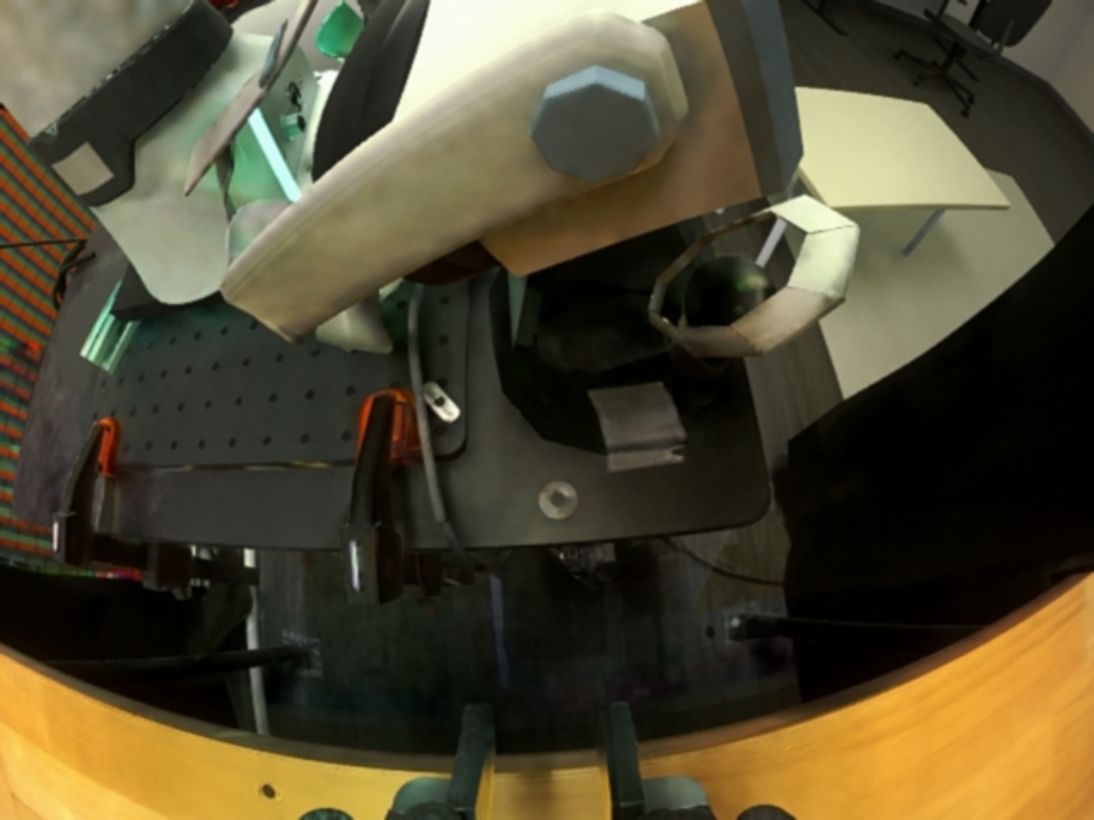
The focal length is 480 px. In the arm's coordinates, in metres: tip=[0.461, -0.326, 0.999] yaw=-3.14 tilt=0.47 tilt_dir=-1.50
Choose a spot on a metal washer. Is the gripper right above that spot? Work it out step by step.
Metal washer: at (571, 494)
Spot straight below the gripper: (561, 601)
Gap right in the picture ≈ 0.009 m
Gap up in the picture ≈ 0.083 m
Picture right, in the arm's axes = (cos(yaw), sin(yaw)) = (cos(-3.14), sin(-3.14)) = (-1.000, -0.002)
Picture up, in the arm's axes = (-sin(yaw), cos(yaw)) = (0.002, -1.000)
Move = gap right × picture right + gap up × picture up = 0.009 × (-1.000, -0.002) + 0.083 × (0.002, -1.000) = (-0.009, -0.083) m
Target = tip + move = (0.461, -0.326) + (-0.009, -0.083) = (0.452, -0.409) m
Distance to move = √((-0.009)² + (-0.083)²) = 0.083 m
Lined up (within 0.02 m)? 0.083 ≥ 0.02, so no
